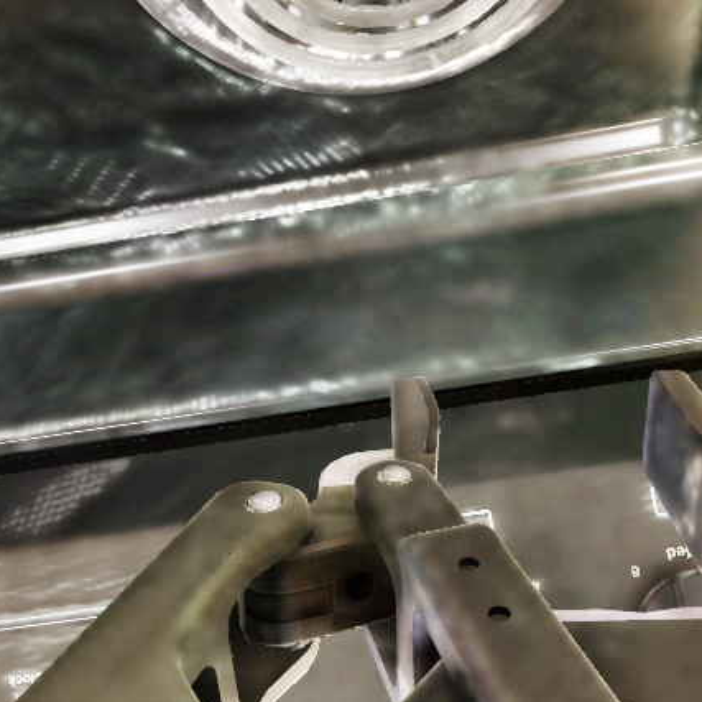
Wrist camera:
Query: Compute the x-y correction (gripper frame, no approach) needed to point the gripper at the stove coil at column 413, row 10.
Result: 1.9 cm left, 7.8 cm up
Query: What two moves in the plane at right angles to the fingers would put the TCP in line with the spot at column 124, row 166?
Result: 14.6 cm left, 1.4 cm up
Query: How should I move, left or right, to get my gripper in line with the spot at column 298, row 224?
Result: Left
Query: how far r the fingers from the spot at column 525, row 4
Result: 19.9 cm
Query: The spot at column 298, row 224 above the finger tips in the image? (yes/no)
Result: Yes
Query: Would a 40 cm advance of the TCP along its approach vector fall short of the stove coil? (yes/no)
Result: No
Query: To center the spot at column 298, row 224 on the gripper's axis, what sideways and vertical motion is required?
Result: 7.1 cm left, 1.5 cm down
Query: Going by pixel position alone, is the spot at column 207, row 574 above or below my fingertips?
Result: Below
